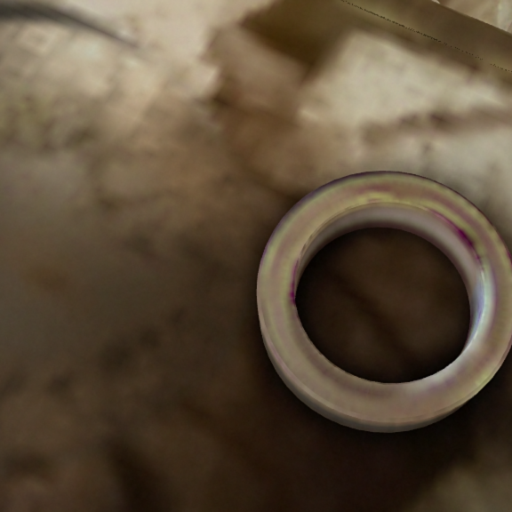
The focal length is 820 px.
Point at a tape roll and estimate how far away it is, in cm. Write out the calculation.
Pixel: (392, 412)
Edges: (388, 170), (388, 432)
Size in the image = 432 − 170 = 262 px
Physical size ≈ 5.0 cm
Distance = focal length × physical size / size in the image = 820 × 5.0 / 262 = 15.6 cm
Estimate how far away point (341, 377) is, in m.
0.146
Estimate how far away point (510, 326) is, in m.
0.152
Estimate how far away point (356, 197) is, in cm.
15.8
